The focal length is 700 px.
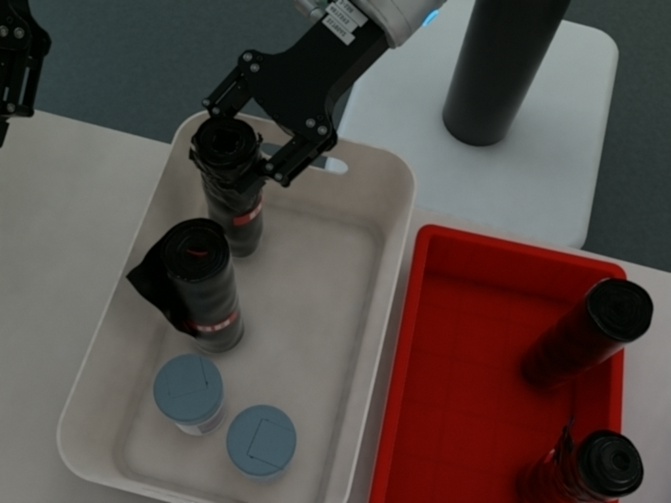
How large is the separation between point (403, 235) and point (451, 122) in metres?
0.772

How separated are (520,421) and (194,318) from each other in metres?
0.284

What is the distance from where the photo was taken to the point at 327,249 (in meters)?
0.640

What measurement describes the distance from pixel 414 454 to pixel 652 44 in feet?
5.049

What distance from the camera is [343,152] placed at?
57.3cm

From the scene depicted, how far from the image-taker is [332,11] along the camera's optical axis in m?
0.486

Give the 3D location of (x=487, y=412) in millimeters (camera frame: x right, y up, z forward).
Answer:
(128, -135, 586)

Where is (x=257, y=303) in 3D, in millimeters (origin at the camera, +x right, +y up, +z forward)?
(-69, -46, 615)

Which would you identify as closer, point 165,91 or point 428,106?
point 428,106

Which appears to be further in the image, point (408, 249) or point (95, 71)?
point (95, 71)

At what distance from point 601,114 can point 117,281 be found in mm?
1077

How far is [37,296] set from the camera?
60.9 cm

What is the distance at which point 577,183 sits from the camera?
4.100 feet

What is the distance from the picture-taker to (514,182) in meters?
1.246

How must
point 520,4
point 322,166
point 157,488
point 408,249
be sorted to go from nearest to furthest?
point 157,488 < point 408,249 < point 520,4 < point 322,166

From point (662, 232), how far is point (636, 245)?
7.2 centimetres

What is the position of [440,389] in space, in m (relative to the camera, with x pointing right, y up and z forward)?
(0.089, -0.117, 0.592)

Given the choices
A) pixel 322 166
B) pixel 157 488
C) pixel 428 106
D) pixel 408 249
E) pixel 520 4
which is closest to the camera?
pixel 157 488

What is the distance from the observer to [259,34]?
1.681 metres

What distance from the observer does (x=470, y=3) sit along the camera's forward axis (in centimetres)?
140.2

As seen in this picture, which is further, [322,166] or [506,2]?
[322,166]

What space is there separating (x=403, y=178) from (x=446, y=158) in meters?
0.718

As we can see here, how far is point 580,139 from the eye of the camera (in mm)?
1286
